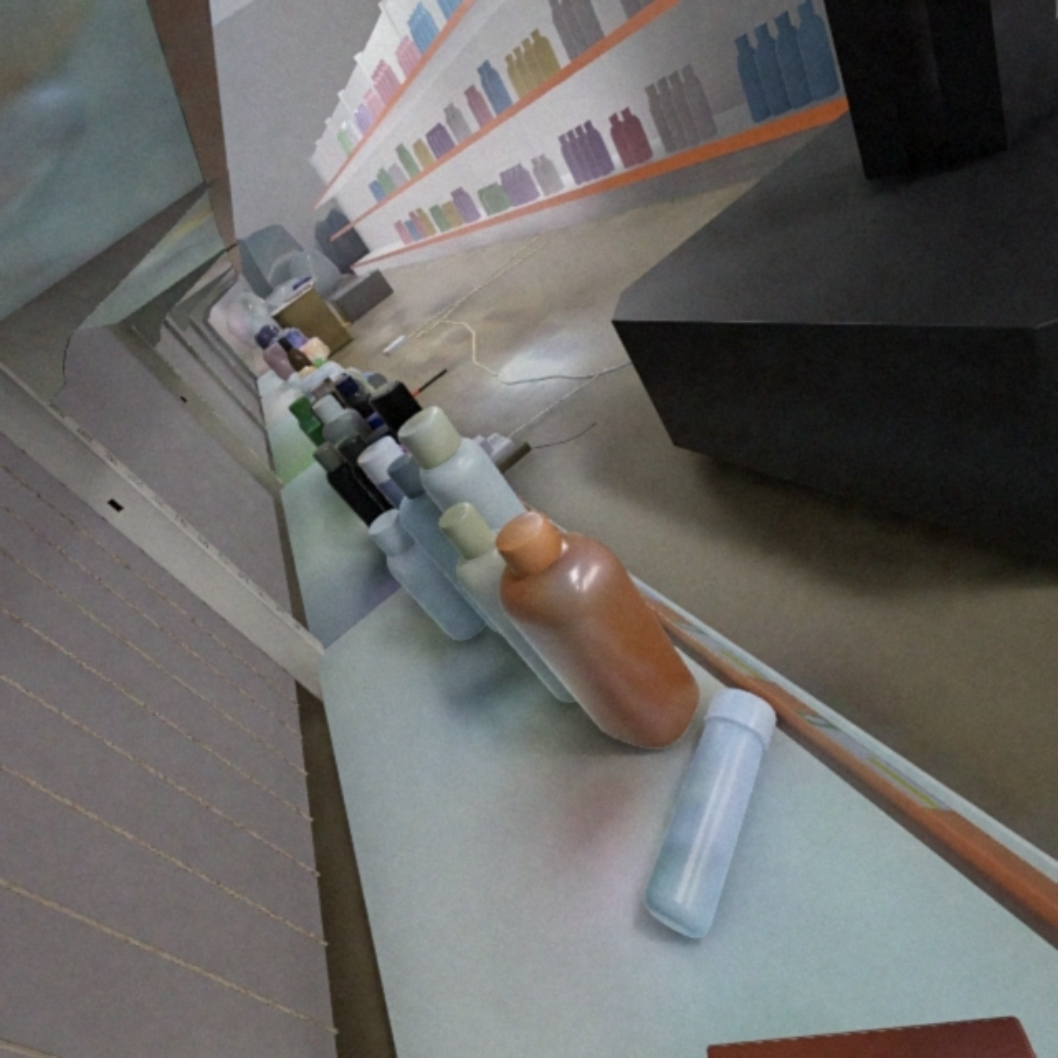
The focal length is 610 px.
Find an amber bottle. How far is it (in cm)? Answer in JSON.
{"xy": [604, 647], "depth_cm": 39.8}
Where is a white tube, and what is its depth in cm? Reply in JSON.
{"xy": [690, 865], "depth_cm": 35.5}
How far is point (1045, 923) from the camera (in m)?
0.283
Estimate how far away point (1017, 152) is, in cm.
54.3
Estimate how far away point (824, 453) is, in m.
0.621
